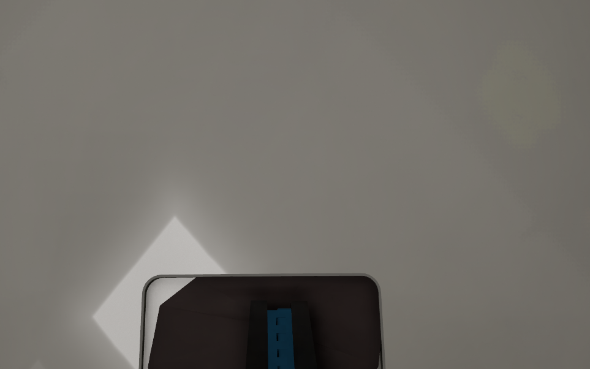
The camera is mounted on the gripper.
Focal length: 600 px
Between the spot at (394, 265) and the spot at (108, 258), how far is it?
[1] 2.7 inches
[2] 7.7 inches
[3] 4.6 inches
[4] 1.6 inches
[1] 2.7 inches
From where this photo was taken, how far away is the spot at (108, 258)?
[1] 5.7 inches
[2] 10.9 inches
[3] 20.8 inches
[1] 5.7 inches
What depth does the camera see the spot at (129, 287) at?
[1] 10.9 inches
[2] 5.6 inches
[2] 5.6 inches
Can you tell how far the spot at (361, 164) is from the camera?
[1] 0.8 inches
[2] 1.6 inches
[3] 3.1 inches
[4] 6.0 inches
[4] 6.0 inches
what depth is the spot at (537, 266) at
[1] 6.0 inches
[2] 3.5 inches
[1] 6.0 inches
What's the camera depth reading for the spot at (241, 42)?
[1] 6.3 inches
[2] 11.6 inches
[3] 3.4 inches
[1] 6.3 inches
